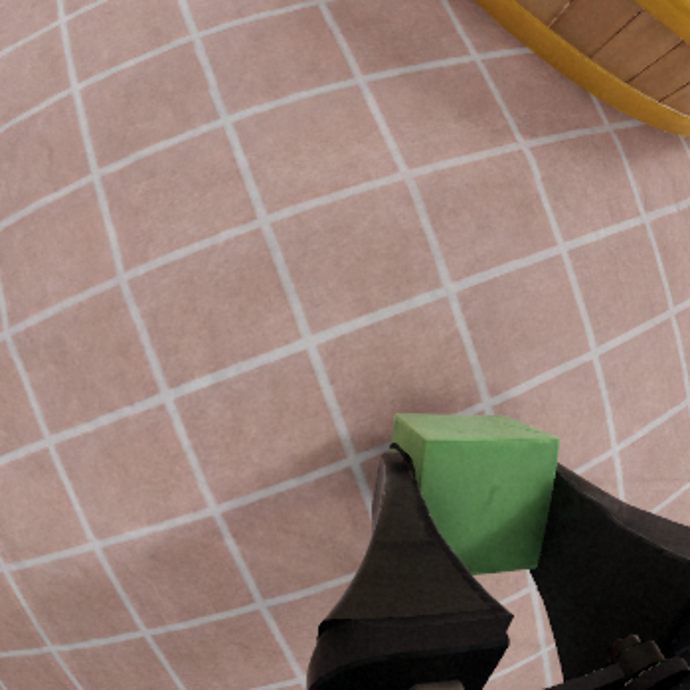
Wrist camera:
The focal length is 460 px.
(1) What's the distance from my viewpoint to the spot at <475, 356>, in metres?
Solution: 0.145 metres
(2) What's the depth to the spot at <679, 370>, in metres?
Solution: 0.157 metres
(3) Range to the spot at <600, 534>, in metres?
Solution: 0.078 metres
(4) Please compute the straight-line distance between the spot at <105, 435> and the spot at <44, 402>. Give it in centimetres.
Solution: 2.5 centimetres
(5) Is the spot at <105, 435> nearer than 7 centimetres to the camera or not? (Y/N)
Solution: N
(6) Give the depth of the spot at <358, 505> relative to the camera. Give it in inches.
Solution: 5.6 inches
